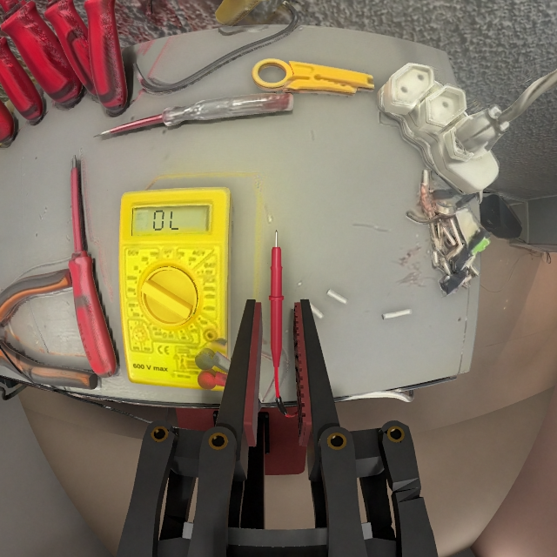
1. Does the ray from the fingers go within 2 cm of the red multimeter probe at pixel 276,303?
yes
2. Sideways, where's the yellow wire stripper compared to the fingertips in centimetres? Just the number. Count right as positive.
2.3
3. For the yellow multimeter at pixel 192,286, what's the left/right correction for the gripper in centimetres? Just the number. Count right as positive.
-4.9
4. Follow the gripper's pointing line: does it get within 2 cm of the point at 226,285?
no
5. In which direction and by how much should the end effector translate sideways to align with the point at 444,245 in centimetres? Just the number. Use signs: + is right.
12.6
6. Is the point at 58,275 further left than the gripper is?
yes
